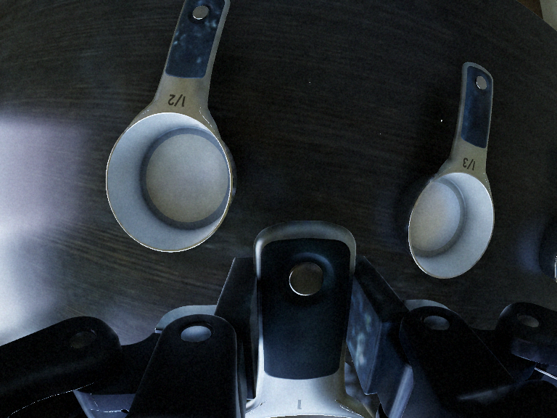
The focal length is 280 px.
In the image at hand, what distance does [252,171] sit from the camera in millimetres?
164

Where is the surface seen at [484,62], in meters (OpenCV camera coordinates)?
(0.153, -0.109, 0.148)

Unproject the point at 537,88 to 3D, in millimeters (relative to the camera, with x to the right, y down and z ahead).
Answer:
(219, -102, 148)

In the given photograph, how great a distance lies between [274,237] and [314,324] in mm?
25

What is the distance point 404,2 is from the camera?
0.469 ft

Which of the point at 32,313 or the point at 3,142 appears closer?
the point at 3,142

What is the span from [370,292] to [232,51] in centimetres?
15.7

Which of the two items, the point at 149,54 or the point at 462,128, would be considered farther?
the point at 149,54

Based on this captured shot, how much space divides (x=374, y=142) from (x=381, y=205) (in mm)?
39

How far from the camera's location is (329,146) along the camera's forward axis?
0.161 m

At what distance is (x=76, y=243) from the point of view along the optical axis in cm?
17.4

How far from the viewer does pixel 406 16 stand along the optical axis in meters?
0.145

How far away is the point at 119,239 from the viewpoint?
0.568 ft

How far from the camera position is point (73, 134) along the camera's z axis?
0.161 metres

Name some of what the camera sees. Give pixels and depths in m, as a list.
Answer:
- metal measuring cup [439,239]: 0.168 m

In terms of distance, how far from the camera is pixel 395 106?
0.513ft

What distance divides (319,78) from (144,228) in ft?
0.447

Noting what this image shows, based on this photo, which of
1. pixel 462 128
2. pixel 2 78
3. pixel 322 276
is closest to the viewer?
pixel 322 276
